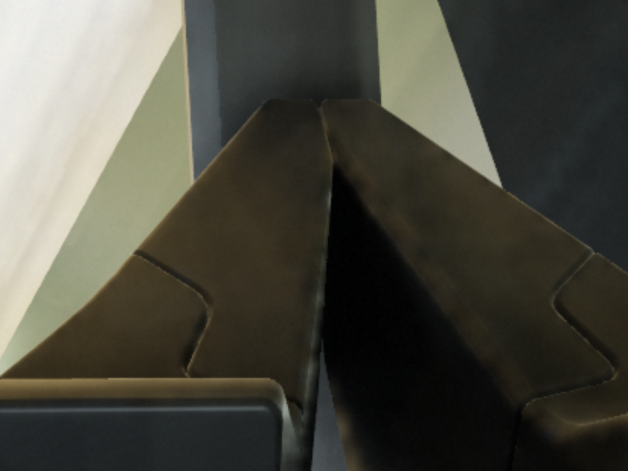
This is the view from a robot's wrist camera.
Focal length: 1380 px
the surface at (343, 6) depth ... 11.8 cm
the surface at (54, 383) depth ... 3.8 cm
the surface at (381, 197) depth ... 8.7 cm
the surface at (467, 380) depth ... 7.0 cm
the surface at (139, 122) depth ... 114.6 cm
the surface at (566, 334) depth ... 6.9 cm
the surface at (290, 185) camera range ... 8.9 cm
3D distance between the surface at (343, 6) and the surface at (381, 197) ... 3.5 cm
